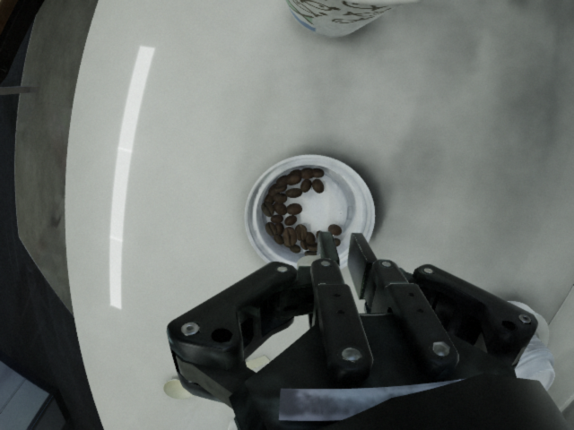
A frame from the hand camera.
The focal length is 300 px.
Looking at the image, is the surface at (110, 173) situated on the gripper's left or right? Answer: left
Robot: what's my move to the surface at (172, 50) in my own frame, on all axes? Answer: left 116 mm, up 126 mm, forward 62 mm
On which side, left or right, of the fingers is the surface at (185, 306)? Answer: left
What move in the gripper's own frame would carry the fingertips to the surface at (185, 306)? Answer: left 128 mm, down 96 mm, forward 65 mm
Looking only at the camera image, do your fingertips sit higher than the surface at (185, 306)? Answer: yes
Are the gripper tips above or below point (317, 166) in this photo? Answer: below
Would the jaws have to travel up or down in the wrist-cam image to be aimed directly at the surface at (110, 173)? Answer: up
